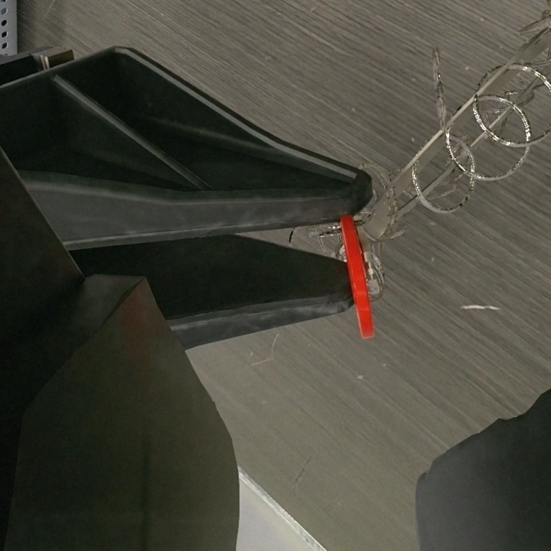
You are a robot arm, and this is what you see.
Q1. Which object lies further away from the lens, the surface at (49, 191) or the surface at (156, 328)? Use a full sentence.
A1. Between the surface at (49, 191) and the surface at (156, 328), the greater distance from the camera belongs to the surface at (49, 191).

Q2. Please tell me the depth of the surface at (313, 432) as seen from the camera. Roughly is fine. Use a full sentence.
A2. The distance between the lens and the surface at (313, 432) is 22 inches.

Q3. What distance separates the surface at (376, 16) from the camera? Roughly is fine. Use a full sentence.
A3. From the lens, the surface at (376, 16) is about 15 inches away.

Q4. Is the surface at (389, 529) in front of the surface at (184, 93), as seen from the camera?
A4. No.

